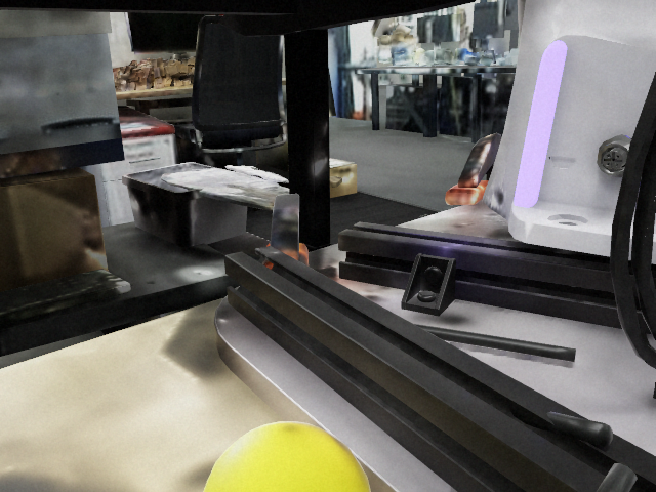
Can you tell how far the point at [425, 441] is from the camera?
About 17.6 centimetres.

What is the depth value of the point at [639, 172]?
About 18.3 centimetres.

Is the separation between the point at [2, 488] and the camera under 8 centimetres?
Nope.

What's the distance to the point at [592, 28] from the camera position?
About 26.0 centimetres.

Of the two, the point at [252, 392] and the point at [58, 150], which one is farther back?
The point at [58, 150].

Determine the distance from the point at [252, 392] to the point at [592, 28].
About 20.7 centimetres.

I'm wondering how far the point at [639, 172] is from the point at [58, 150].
About 124.4 centimetres.

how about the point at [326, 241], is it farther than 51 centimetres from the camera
Yep.

